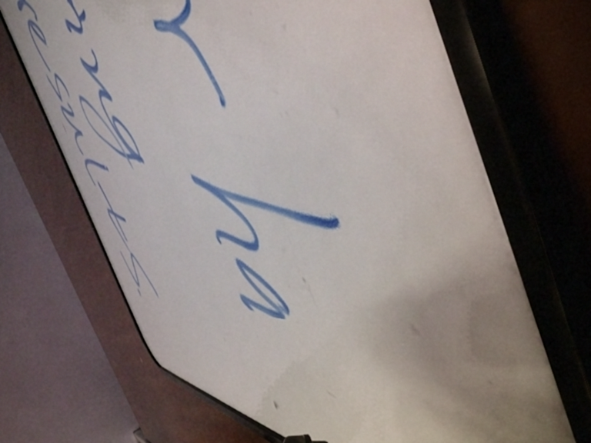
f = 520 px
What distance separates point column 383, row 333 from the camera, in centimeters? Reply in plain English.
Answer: Looking through the camera, point column 383, row 333 is about 10.7 cm away.
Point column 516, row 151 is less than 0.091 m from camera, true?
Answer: yes
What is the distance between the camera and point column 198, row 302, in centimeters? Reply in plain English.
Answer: Point column 198, row 302 has a depth from the camera of 20.3 cm.
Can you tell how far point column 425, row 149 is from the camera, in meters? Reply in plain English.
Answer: Point column 425, row 149 sits 0.079 m from the camera.
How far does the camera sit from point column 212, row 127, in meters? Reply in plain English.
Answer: The camera is separated from point column 212, row 127 by 0.135 m.
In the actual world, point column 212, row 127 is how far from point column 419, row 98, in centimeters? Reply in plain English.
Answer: The straight-line distance between point column 212, row 127 and point column 419, row 98 is 7.1 cm.
